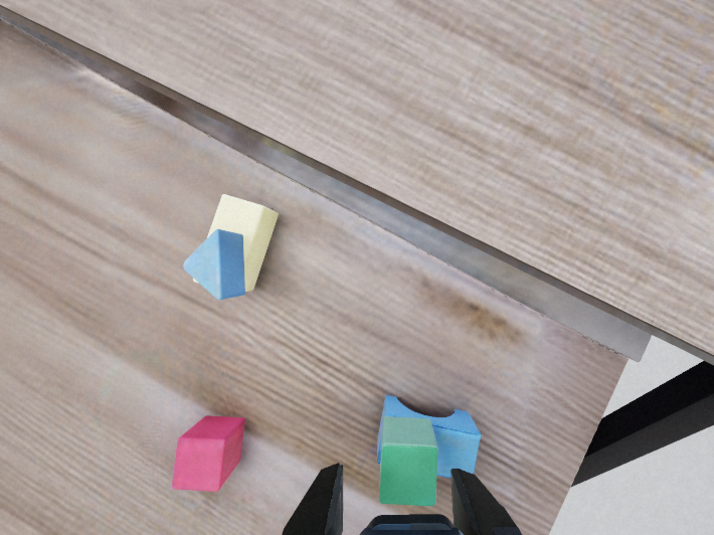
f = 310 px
Determine the left-right offset of the blue triangular block located at 220,273 from the fingertips. (in inches) Leave out the unit. Count left as positive. Answer: 4
Check whether the red cube located at 195,469 sits less than 2.8 inches away from the jaw tips. Write 1 for yes and 0 for no. Answer: 0
Would the green cube located at 413,437 remain out ahead of the end effector after it moves 0.32 inches forward? Write 1 for yes and 0 for no. Answer: 1
Move the end effector until it points at the yellow block located at 257,225 — how far in each direction, sideways and vertical? (in inches) Leave out the unit. Use signs: + is left and down. Answer: [4, -5]
How much lateral travel brings the tool tip in line with the spot at 518,399? (in inches) Leave out the unit. Count left as positive. Answer: -3
